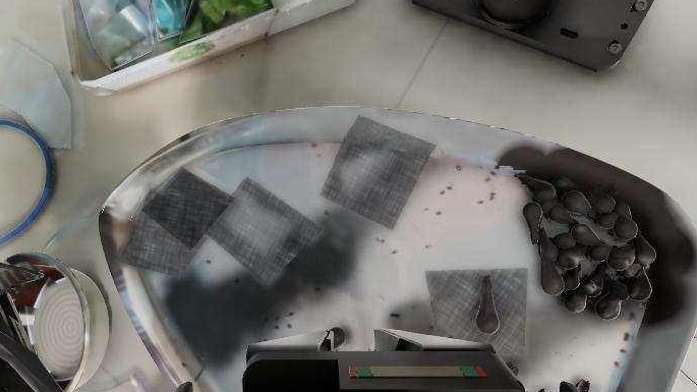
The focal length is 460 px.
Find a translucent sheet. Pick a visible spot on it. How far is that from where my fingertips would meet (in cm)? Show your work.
Where the fingertips would meet: at (353, 347), depth ≈ 20.4 cm
Translucent sheet: at (19, 70), depth ≈ 61.4 cm
Forward = object depth - fingertip depth = 61.4 - 20.4 = 41.0 cm
Right of the fingertips ≈ -42.0 cm
Down from the fingertips ≈ -25.1 cm
Total distance = √(forward² + right² + down²) = √(41.0² + (-42.0)² + (-25.1)²) = 63.8 cm
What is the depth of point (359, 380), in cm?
11.0
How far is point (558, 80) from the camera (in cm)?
40.4
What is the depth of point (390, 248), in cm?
27.3
